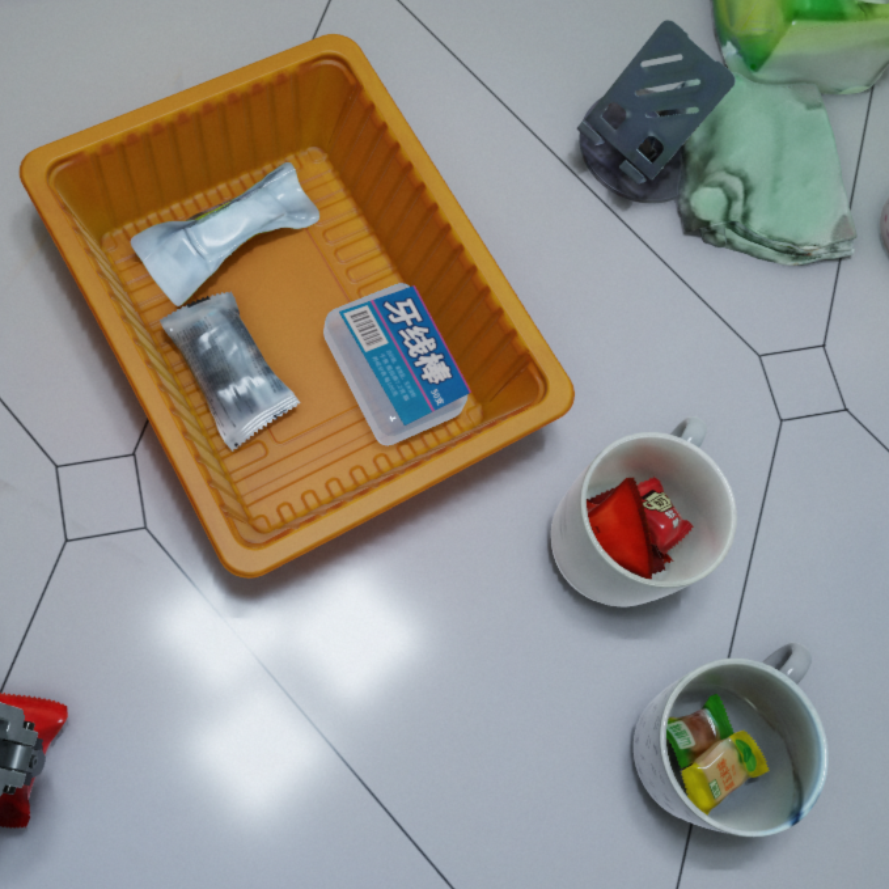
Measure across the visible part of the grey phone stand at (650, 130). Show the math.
Real size ≈ 9.9 cm
Endpoints: (604, 186), (712, 58)
Apparent size = sqrt((712 - 604)^2 + (186 - 58)^2) = 167 px
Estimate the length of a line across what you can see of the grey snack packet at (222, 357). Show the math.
Real size ≈ 8.3 cm
Endpoints: (189, 303), (264, 425)
Apparent size = sqrt((264 - 189)^2 + (425 - 303)^2) = 143 px
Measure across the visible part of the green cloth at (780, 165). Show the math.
Real size ≈ 10.5 cm
Endpoints: (678, 189), (837, 153)
Apparent size = sqrt((837 - 678)^2 + (189 - 153)^2) = 163 px
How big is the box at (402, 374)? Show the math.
Real size ≈ 8.2 cm
Endpoints: (363, 297), (430, 427)
Apparent size = sqrt((430 - 363)^2 + (427 - 297)^2) = 146 px
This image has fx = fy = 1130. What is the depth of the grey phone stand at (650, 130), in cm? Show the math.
Distance from the camera = focal length * real size / apparent size = 1130 * 9.9 / 167 = 67.0 cm
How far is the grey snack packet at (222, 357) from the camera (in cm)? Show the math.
Distance from the camera = focal length * real size / apparent size = 1130 * 8.3 / 143 = 65.6 cm
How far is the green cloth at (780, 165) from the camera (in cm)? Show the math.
Distance from the camera = focal length * real size / apparent size = 1130 * 10.5 / 163 = 72.8 cm
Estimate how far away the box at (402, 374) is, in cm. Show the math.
Distance from the camera = focal length * real size / apparent size = 1130 * 8.2 / 146 = 63.5 cm
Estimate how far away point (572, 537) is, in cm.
57.3
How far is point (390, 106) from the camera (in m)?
0.636
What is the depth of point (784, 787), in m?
0.563
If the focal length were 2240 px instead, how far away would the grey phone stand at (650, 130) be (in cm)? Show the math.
Distance from the camera = focal length * real size / apparent size = 2240 * 9.9 / 167 = 132.8 cm
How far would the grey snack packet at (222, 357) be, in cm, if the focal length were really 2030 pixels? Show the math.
Distance from the camera = focal length * real size / apparent size = 2030 * 8.3 / 143 = 117.8 cm
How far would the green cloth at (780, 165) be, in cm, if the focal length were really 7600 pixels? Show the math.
Distance from the camera = focal length * real size / apparent size = 7600 * 10.5 / 163 = 489.6 cm
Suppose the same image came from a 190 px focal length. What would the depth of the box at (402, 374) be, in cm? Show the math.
Distance from the camera = focal length * real size / apparent size = 190 * 8.2 / 146 = 10.7 cm
